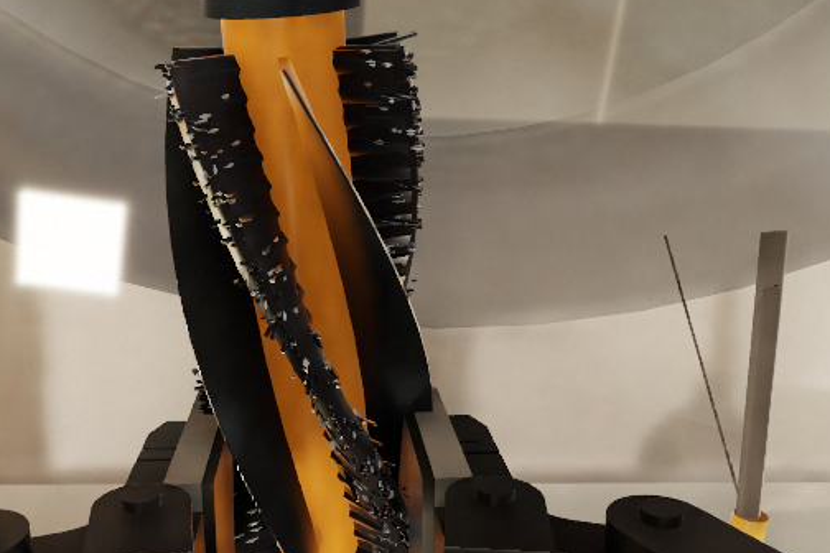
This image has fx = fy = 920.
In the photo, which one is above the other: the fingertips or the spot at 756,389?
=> the spot at 756,389
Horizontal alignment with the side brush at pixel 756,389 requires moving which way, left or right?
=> right
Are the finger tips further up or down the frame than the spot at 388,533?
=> up
